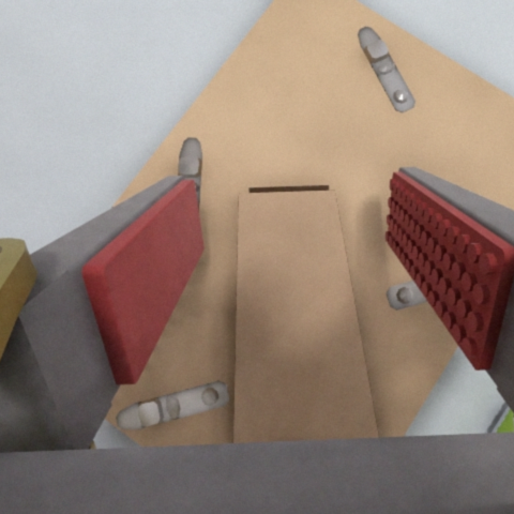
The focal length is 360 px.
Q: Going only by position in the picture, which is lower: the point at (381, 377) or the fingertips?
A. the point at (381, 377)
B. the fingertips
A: A
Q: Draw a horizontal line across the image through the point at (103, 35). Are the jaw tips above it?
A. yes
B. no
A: B
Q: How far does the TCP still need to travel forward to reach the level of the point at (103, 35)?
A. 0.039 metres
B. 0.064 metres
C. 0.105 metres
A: B
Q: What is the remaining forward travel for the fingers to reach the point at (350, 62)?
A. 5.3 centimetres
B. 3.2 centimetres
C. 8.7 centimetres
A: A
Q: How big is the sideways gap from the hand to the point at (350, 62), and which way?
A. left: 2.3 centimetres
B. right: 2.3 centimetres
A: B
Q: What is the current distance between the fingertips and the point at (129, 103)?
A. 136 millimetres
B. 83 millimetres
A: B
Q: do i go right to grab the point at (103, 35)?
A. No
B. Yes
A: A
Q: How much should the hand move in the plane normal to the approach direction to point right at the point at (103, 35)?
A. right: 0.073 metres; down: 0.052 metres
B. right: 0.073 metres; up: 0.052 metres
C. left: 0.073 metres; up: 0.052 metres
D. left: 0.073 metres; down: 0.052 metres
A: C
